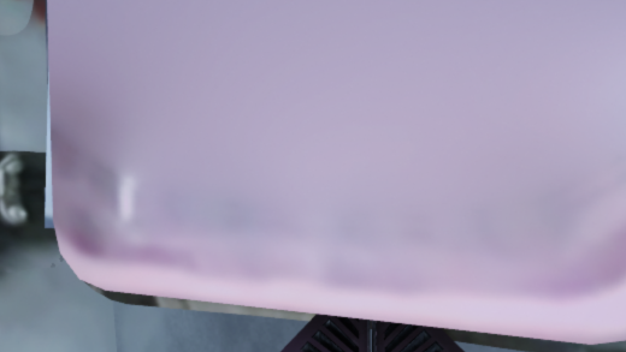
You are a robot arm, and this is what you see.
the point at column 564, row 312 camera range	8.6 cm.
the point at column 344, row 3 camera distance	9.8 cm.
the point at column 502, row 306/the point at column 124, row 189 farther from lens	The point at column 124, row 189.
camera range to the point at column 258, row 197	10.6 cm.
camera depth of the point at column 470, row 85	9.0 cm.
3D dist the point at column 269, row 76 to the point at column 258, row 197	1.9 cm.
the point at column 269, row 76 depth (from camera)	10.4 cm.
